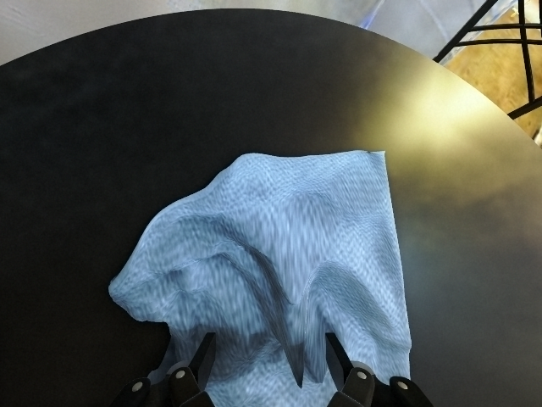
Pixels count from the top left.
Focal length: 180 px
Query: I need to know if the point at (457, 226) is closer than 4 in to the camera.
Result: No
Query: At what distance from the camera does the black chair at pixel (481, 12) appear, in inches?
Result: 21.7 in
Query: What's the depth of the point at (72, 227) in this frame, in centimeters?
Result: 16.4 cm
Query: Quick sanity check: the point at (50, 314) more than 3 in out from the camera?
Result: Yes
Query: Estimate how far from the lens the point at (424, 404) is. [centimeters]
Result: 8.2 cm
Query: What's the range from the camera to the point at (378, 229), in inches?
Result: 8.3 in
